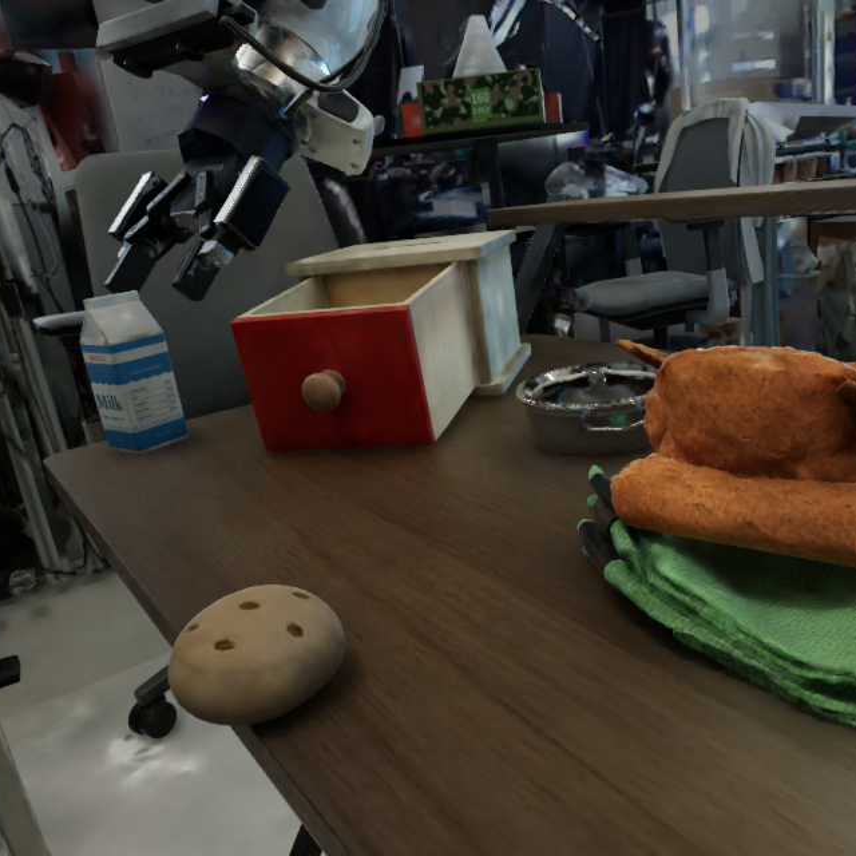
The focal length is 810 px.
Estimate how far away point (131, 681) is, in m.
1.59
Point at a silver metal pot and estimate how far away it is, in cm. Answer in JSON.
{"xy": [621, 436], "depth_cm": 44.7}
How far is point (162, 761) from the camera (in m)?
1.34
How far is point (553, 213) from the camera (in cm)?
68.2
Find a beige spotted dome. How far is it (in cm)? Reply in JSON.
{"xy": [264, 660], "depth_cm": 24.2}
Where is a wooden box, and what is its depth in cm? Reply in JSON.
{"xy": [409, 304], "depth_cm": 47.4}
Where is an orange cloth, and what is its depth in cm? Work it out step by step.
Position in the image: (737, 424)
Opposite edges: (780, 553), (791, 347)
Span in pixels = sqrt((791 - 780)**2 + (553 - 347)**2) = 206 px
Actual span ~ 6.6 cm
Depth = focal length * actual span / span in pixels = 810 * 6.6 / 206 = 26.0 cm
